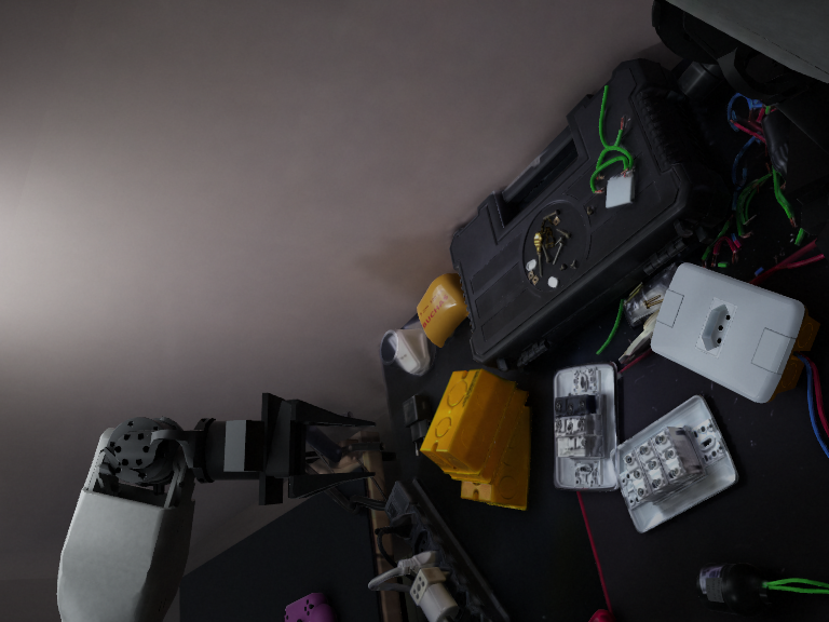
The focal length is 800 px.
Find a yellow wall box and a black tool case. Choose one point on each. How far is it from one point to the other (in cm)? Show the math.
Yellow wall box: at (454, 450), depth ≈ 80.7 cm
Black tool case: at (486, 273), depth ≈ 86.2 cm
Gap in the image plane ≈ 18.4 cm
Depth gap = 86.2 - 80.7 = 5.5 cm
Distance = √(gap in the image plane² + depth gap²) = √(18.4² + 5.5²) = 19.2 cm
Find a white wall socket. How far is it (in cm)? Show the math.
Pixel: (725, 313)
Edge pixels: (714, 381), (753, 285)
Apparent size = √((753 - 714)² + (381 - 285)²) = 104 px
Physical size ≈ 7.7 cm
Depth = focal length × physical size / apparent size = 800 × 7.7 / 104 = 59.2 cm
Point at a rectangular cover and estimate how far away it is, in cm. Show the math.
Pixel: (666, 308)
Edge pixels: (664, 323), (675, 292)
Apparent size = √((675 - 664)² + (323 - 292)²) = 33 px
Physical size ≈ 2.7 cm
Depth = focal length × physical size / apparent size = 800 × 2.7 / 33 = 65.5 cm
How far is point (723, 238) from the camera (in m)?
0.68
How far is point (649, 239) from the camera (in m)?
0.68
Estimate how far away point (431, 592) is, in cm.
85.8
